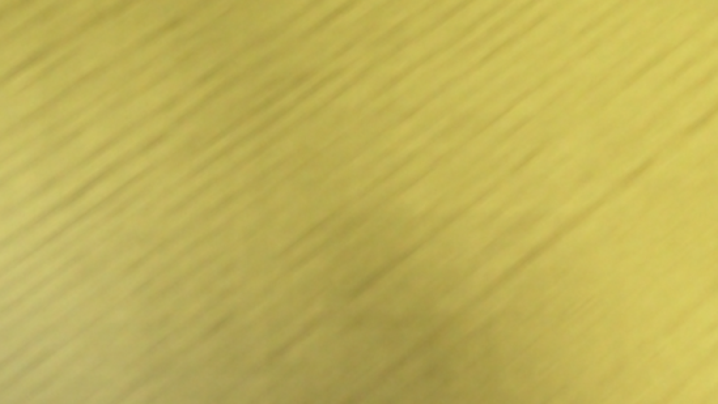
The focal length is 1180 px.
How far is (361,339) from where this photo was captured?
7.49 inches

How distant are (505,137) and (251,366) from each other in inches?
2.27

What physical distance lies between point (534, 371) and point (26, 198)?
87 millimetres

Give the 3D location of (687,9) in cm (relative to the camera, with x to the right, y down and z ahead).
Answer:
(5.8, -3.4, 21.0)

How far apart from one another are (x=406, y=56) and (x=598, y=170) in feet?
0.125

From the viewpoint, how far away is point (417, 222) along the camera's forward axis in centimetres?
19.5

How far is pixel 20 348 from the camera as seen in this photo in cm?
18.3

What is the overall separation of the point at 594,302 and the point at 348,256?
0.042 meters

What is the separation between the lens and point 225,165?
193mm

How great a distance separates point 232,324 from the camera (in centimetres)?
18.8

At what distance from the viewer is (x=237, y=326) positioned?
0.188 metres

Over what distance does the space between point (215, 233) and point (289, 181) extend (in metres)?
0.015

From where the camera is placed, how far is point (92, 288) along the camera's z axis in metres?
0.186

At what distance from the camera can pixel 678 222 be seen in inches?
7.93

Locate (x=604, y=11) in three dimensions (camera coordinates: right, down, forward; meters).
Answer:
(0.043, -0.033, 0.207)

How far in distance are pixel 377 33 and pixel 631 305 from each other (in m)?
0.063

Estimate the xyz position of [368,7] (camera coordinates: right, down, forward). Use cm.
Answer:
(0.2, -3.3, 20.2)

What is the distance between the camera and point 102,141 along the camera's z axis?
0.627ft
